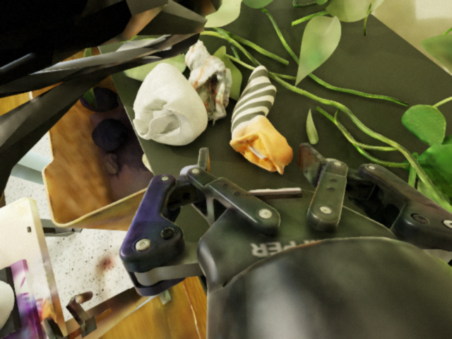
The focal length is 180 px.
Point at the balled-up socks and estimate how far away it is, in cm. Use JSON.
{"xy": [174, 118], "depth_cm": 17.6}
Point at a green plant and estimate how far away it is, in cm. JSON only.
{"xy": [438, 162], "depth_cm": 16.1}
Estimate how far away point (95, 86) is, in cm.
40.7
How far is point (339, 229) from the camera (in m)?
0.078
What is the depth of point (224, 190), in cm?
9.2
